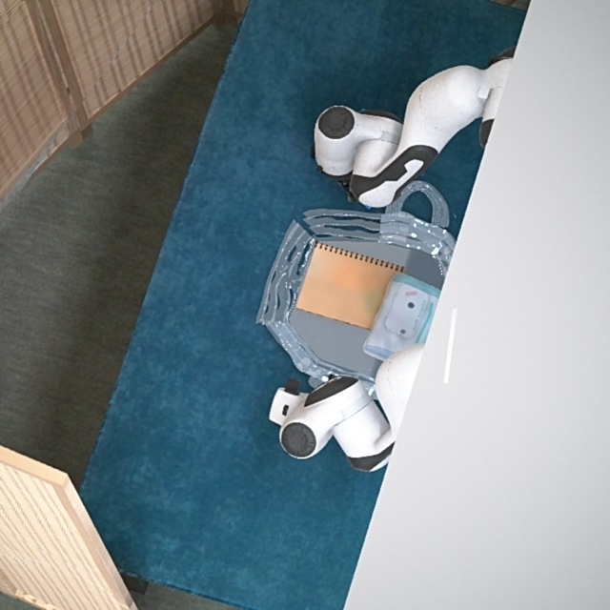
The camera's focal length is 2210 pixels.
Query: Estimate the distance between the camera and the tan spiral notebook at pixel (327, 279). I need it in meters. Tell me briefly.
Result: Somewhere near 4.50 metres.
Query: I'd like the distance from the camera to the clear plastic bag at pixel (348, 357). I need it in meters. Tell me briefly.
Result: Approximately 4.45 metres.
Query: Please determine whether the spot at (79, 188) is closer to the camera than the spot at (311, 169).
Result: Nope
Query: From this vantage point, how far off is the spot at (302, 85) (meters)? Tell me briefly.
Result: Maybe 4.65 metres.
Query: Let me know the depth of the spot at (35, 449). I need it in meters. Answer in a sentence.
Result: It's about 5.18 metres away.
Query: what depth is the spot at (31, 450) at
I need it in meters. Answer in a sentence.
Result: The camera is 5.18 metres from the spot at (31, 450).
